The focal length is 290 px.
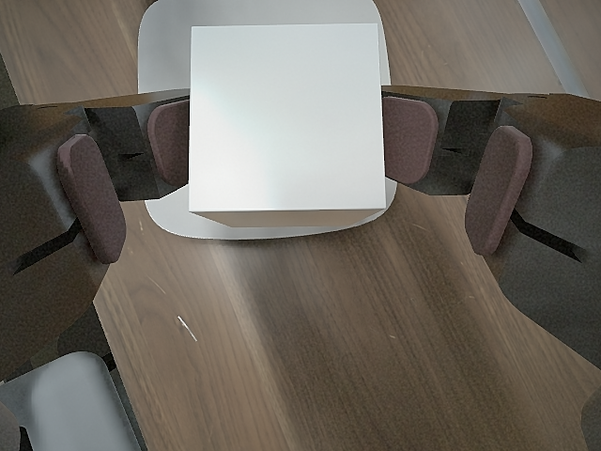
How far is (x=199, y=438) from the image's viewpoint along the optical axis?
23.9 centimetres

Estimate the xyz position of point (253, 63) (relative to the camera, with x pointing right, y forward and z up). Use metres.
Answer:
(-0.016, 0.100, 0.056)

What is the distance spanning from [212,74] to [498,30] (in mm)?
302

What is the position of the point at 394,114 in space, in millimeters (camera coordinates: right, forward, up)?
(35, 109, 41)

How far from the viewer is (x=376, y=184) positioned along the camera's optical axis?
3.81 inches

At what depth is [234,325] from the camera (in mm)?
247

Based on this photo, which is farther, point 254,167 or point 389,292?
point 389,292

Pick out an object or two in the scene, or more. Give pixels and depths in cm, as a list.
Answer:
- white cube [254,145]: 9.7 cm

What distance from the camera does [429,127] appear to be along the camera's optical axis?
9.8cm

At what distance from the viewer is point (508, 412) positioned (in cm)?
24.8

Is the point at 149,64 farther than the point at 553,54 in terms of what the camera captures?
No

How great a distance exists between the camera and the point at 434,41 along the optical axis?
26.9 cm

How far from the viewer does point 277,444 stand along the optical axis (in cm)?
24.1

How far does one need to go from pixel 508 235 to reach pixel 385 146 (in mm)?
63

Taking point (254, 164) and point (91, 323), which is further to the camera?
point (91, 323)

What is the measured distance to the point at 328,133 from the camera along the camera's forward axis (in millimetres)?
98

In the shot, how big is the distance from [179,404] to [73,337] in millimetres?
824

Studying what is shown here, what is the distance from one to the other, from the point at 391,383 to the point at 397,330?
4.5 centimetres
